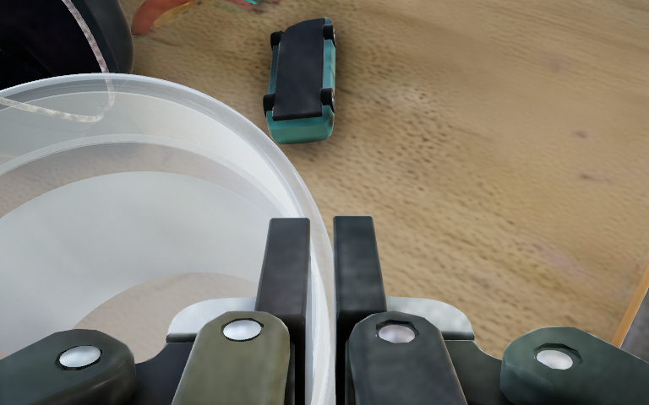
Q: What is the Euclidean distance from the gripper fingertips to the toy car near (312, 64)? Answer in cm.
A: roughly 19.0 cm
